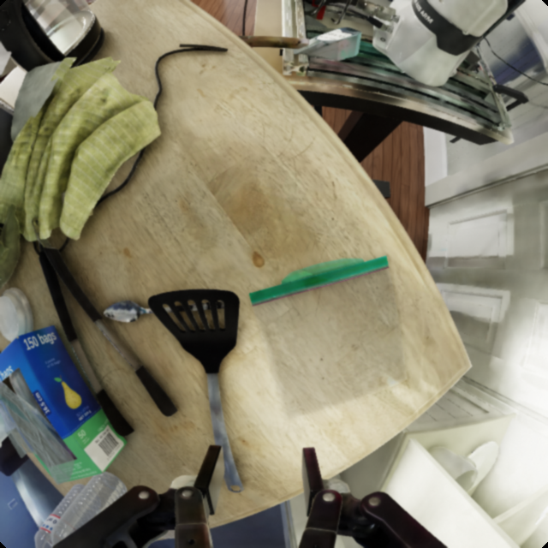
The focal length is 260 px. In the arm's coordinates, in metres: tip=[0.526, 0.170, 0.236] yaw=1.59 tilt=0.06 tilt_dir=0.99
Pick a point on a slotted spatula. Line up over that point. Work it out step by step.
Slotted spatula: pixel (206, 343)
Spot straight below the gripper: (260, 363)
Error right in the picture ~ -0.060 m
Error up in the picture ~ 0.025 m
Picture right, in the arm's axes = (cos(yaw), sin(yaw)) = (cos(1.59), sin(1.59)) = (-0.019, 1.000)
Picture up, in the arm's axes = (-sin(yaw), cos(yaw)) = (-1.000, -0.019)
Move = error right * picture right + error up * picture up = -0.060 * (-0.019, 1.000) + 0.025 * (-1.000, -0.019) = (-0.024, -0.060) m
Target = tip + move = (0.526, 0.170) + (-0.024, -0.060) = (0.502, 0.110) m
Length of the move = sqrt((-0.024)**2 + (-0.060)**2) = 0.065 m
Lined up already (within 0.02 m)? 0.065 >= 0.02, so no
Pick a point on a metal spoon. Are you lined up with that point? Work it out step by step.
Metal spoon: pixel (118, 310)
Spot straight below the gripper: (260, 363)
Error right in the picture ~ -0.172 m
Error up in the picture ~ 0.058 m
Picture right, in the arm's axes = (cos(yaw), sin(yaw)) = (cos(1.59), sin(1.59)) = (-0.019, 1.000)
Picture up, in the arm's axes = (-sin(yaw), cos(yaw)) = (-1.000, -0.019)
Move = error right * picture right + error up * picture up = -0.172 * (-0.019, 1.000) + 0.058 * (-1.000, -0.019) = (-0.055, -0.173) m
Target = tip + move = (0.526, 0.170) + (-0.055, -0.173) = (0.471, -0.003) m
Length of the move = sqrt((-0.055)**2 + (-0.173)**2) = 0.182 m
Lined up (within 0.02 m)? 0.182 >= 0.02, so no
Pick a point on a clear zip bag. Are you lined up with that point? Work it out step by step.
Clear zip bag: pixel (309, 356)
Spot straight below the gripper: (260, 363)
Error right in the picture ~ 0.056 m
Error up in the picture ~ 0.007 m
Picture right, in the arm's axes = (cos(yaw), sin(yaw)) = (cos(1.59), sin(1.59)) = (-0.019, 1.000)
Picture up, in the arm's axes = (-sin(yaw), cos(yaw)) = (-1.000, -0.019)
Move = error right * picture right + error up * picture up = 0.056 * (-0.019, 1.000) + 0.007 * (-1.000, -0.019) = (-0.008, 0.056) m
Target = tip + move = (0.526, 0.170) + (-0.008, 0.056) = (0.518, 0.226) m
Length of the move = sqrt((-0.008)**2 + 0.056**2) = 0.057 m
Lined up (within 0.02 m)? 0.057 >= 0.02, so no
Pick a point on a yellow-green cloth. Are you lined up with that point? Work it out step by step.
Yellow-green cloth: pixel (52, 180)
Spot straight below the gripper: (260, 363)
Error right in the picture ~ -0.255 m
Error up in the picture ~ 0.216 m
Picture right, in the arm's axes = (cos(yaw), sin(yaw)) = (cos(1.59), sin(1.59)) = (-0.019, 1.000)
Picture up, in the arm's axes = (-sin(yaw), cos(yaw)) = (-1.000, -0.019)
Move = error right * picture right + error up * picture up = -0.255 * (-0.019, 1.000) + 0.216 * (-1.000, -0.019) = (-0.211, -0.259) m
Target = tip + move = (0.526, 0.170) + (-0.211, -0.259) = (0.315, -0.089) m
Length of the move = sqrt((-0.211)**2 + (-0.259)**2) = 0.334 m
Lined up (within 0.02 m)? 0.334 >= 0.02, so no
